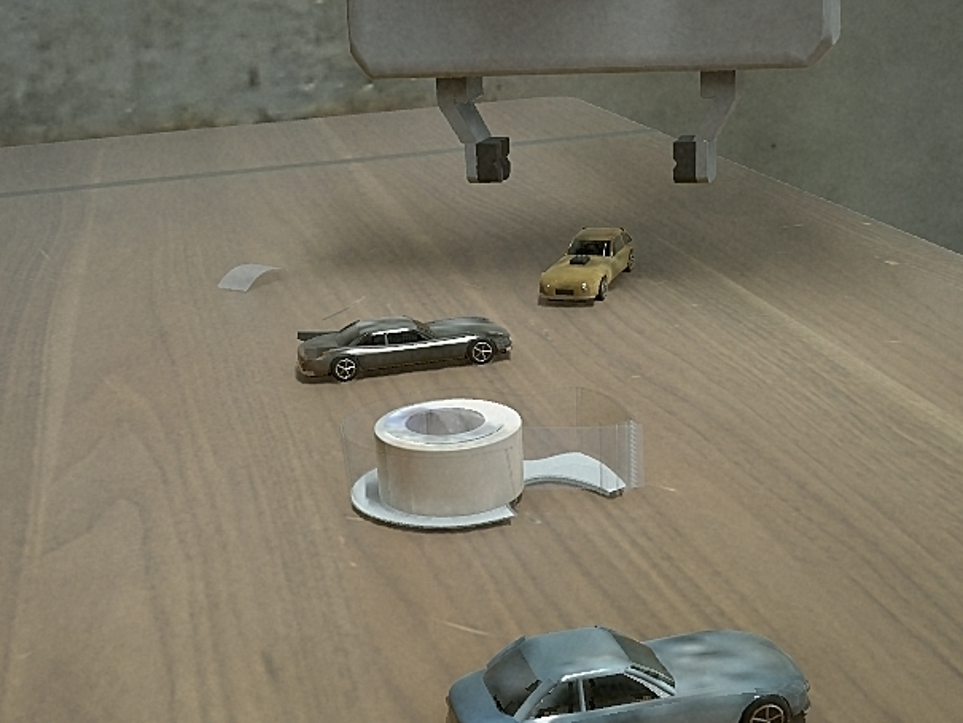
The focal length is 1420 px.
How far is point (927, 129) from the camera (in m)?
1.27
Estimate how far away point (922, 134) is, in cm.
127.5
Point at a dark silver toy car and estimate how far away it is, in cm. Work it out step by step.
Location: (435, 344)
Edge pixels: (297, 358), (507, 331)
Span in the image = sqrt((507 - 297)^2 + (358 - 331)^2) = 212 px
Actual span ≈ 7.9 cm
Distance = focal length * actual span / span in the image = 1420 * 7.9 / 212 = 52.9 cm
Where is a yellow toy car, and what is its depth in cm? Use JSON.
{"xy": [583, 268], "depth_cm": 60.0}
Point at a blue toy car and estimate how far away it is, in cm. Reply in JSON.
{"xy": [712, 691], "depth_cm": 28.1}
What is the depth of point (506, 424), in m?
0.40
